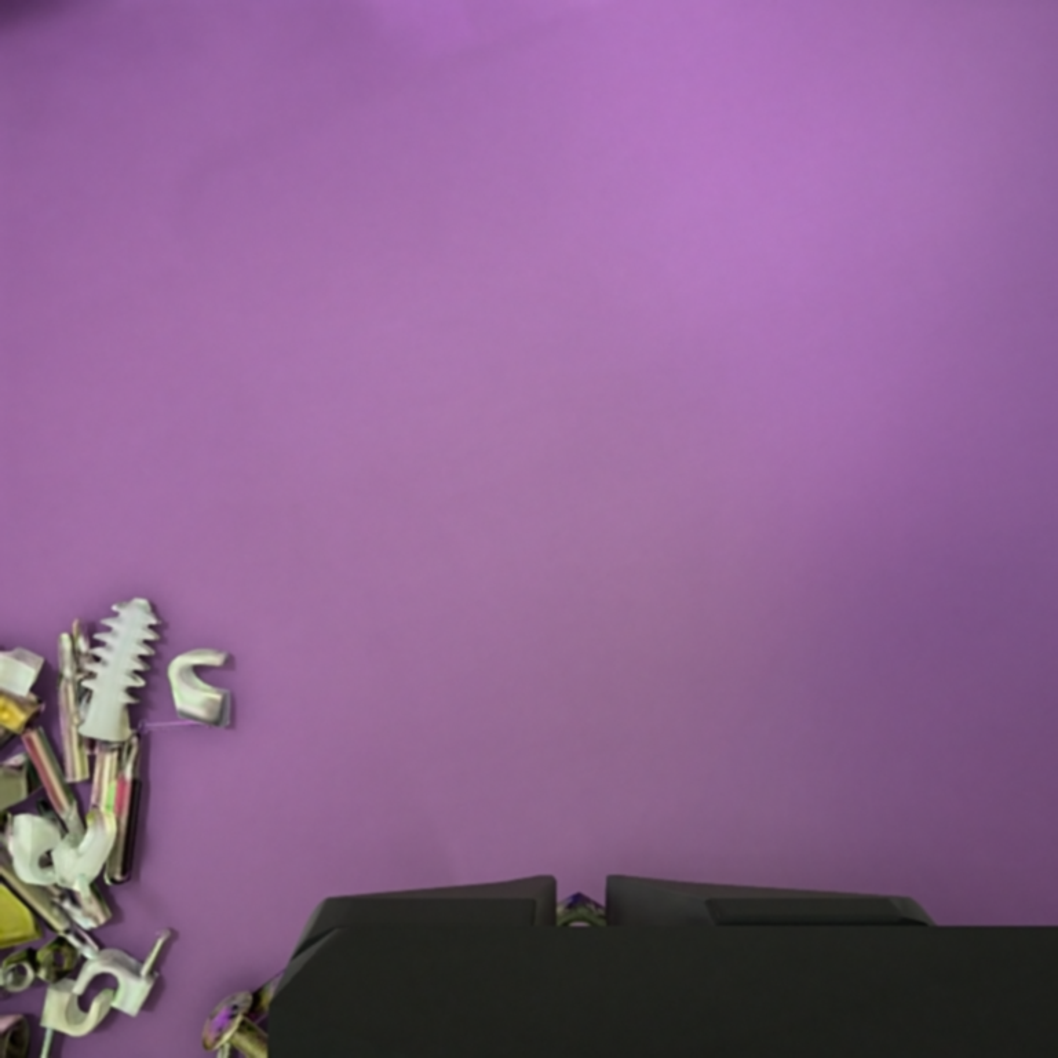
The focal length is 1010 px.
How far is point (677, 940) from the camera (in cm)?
7.9
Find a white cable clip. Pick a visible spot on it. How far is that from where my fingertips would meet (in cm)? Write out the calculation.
Where the fingertips would meet: pixel (579, 918), depth ≈ 15.7 cm
White cable clip: pixel (134, 984), depth ≈ 20.5 cm
Forward = object depth − fingertip depth = 20.5 − 15.7 = 4.8 cm
Right of the fingertips ≈ -8.8 cm
Down from the fingertips ≈ 3.2 cm
Straight-line distance = √(forward² + right² + down²) = √(4.8² + (-8.8)² + 3.2²) = 10.5 cm
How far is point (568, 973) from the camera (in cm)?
7.6
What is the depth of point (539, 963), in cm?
7.6
